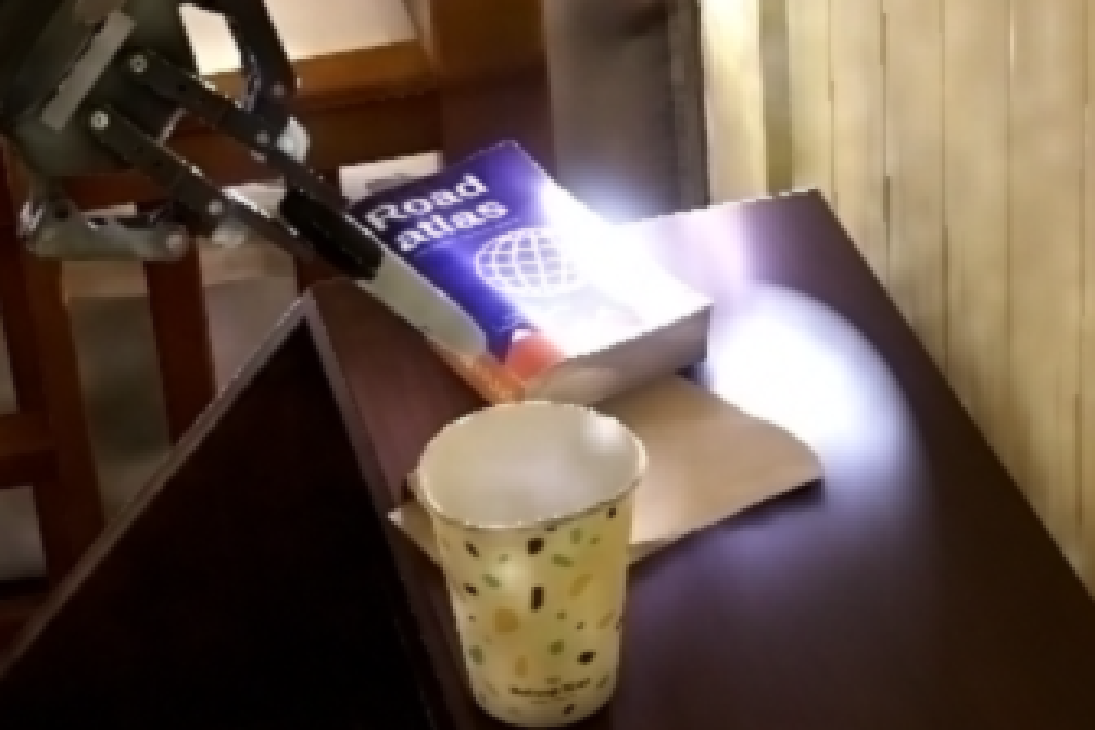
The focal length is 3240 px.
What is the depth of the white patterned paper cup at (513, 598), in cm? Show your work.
Real size: about 13.0 cm
Opposite edges: (497, 716), (540, 401)
Size in pixels = sqrt((540 - 497)^2 + (716 - 401)^2) = 318 px
Depth = focal length * real size / size in pixels = 3240 * 13.0 / 318 = 132.5 cm
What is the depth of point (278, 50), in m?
1.188
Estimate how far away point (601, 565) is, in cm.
128.5
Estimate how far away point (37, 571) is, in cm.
233.5
